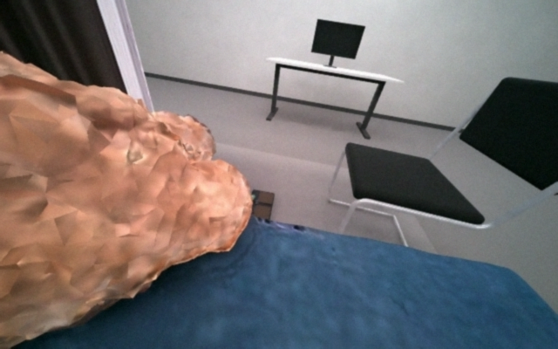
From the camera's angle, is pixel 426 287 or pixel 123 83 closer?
pixel 426 287

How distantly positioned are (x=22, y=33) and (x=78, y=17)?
0.057 meters

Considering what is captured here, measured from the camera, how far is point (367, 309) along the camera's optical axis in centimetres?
12.8

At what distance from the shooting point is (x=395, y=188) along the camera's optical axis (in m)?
0.697

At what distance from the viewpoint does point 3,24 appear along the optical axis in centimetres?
19.4

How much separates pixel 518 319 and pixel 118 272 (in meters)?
0.264

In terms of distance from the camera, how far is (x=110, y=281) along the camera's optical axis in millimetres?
73

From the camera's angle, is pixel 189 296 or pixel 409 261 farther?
pixel 409 261

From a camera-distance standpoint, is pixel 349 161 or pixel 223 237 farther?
pixel 349 161

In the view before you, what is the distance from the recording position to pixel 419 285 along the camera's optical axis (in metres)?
0.147

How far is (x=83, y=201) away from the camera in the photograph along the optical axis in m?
0.060

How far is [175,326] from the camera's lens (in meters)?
0.107

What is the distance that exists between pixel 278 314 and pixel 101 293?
3.77 inches

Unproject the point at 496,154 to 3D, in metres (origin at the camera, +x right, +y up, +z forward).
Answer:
(0.844, 0.076, 0.695)

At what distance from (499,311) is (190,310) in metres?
0.228

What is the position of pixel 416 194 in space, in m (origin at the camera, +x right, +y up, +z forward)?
(0.522, -0.075, 0.682)

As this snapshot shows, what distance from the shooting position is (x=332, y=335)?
0.372ft
